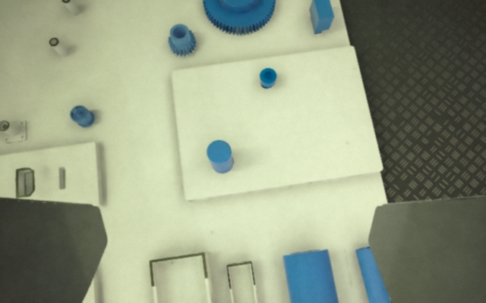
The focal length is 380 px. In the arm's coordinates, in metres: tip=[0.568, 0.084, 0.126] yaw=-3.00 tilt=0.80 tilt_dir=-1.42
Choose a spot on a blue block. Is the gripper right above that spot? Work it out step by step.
Blue block: pixel (324, 10)
Going straight down, the gripper lands at: (241, 235)
Error right in the picture ≈ 0.065 m
Error up in the picture ≈ 0.176 m
Picture right, in the arm's axes = (cos(yaw), sin(yaw)) = (cos(-3.00), sin(-3.00)) = (-0.990, -0.141)
Picture up, in the arm's axes = (-sin(yaw), cos(yaw)) = (0.141, -0.990)
Move = error right * picture right + error up * picture up = 0.065 * (-0.990, -0.141) + 0.176 * (0.141, -0.990) = (-0.040, -0.183) m
Goal = tip + move = (0.568, 0.084) + (-0.040, -0.183) = (0.528, -0.099) m
Length of the move = sqrt((-0.040)^2 + (-0.183)^2) = 0.187 m
Lined up (within 0.02 m)? 0.187 >= 0.02, so no
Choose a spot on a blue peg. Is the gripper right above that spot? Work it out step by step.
Blue peg: pixel (222, 148)
Going straight down, the gripper lands at: (241, 235)
Error right in the picture ≈ -0.013 m
Error up in the picture ≈ 0.055 m
Picture right, in the arm's axes = (cos(yaw), sin(yaw)) = (cos(-3.00), sin(-3.00)) = (-0.990, -0.141)
Picture up, in the arm's axes = (-sin(yaw), cos(yaw)) = (0.141, -0.990)
Move = error right * picture right + error up * picture up = -0.013 * (-0.990, -0.141) + 0.055 * (0.141, -0.990) = (0.021, -0.053) m
Goal = tip + move = (0.568, 0.084) + (0.021, -0.053) = (0.589, 0.031) m
Length of the move = sqrt(0.021^2 + (-0.053)^2) = 0.057 m
Lined up (within 0.02 m)? 0.057 >= 0.02, so no
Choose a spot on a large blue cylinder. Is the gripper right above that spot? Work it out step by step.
Large blue cylinder: pixel (304, 270)
Going straight down, the gripper lands at: (241, 235)
Error right in the picture ≈ 0.042 m
Error up in the picture ≈ -0.023 m
Picture right, in the arm's axes = (cos(yaw), sin(yaw)) = (cos(-3.00), sin(-3.00)) = (-0.990, -0.141)
Picture up, in the arm's axes = (-sin(yaw), cos(yaw)) = (0.141, -0.990)
Move = error right * picture right + error up * picture up = 0.042 * (-0.990, -0.141) + (-0.023) * (0.141, -0.990) = (-0.045, 0.017) m
Goal = tip + move = (0.568, 0.084) + (-0.045, 0.017) = (0.523, 0.101) m
Length of the move = sqrt((-0.045)^2 + 0.017^2) = 0.048 m
Lined up (within 0.02 m)? 0.048 >= 0.02, so no
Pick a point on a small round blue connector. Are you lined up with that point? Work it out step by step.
Small round blue connector: pixel (84, 121)
Going straight down, the gripper lands at: (241, 235)
Error right in the picture ≈ -0.123 m
Error up in the picture ≈ 0.086 m
Picture right, in the arm's axes = (cos(yaw), sin(yaw)) = (cos(-3.00), sin(-3.00)) = (-0.990, -0.141)
Picture up, in the arm's axes = (-sin(yaw), cos(yaw)) = (0.141, -0.990)
Move = error right * picture right + error up * picture up = -0.123 * (-0.990, -0.141) + 0.086 * (0.141, -0.990) = (0.134, -0.068) m
Goal = tip + move = (0.568, 0.084) + (0.134, -0.068) = (0.702, 0.016) m
Length of the move = sqrt(0.134^2 + (-0.068)^2) = 0.150 m
Lined up (within 0.02 m)? 0.150 >= 0.02, so no
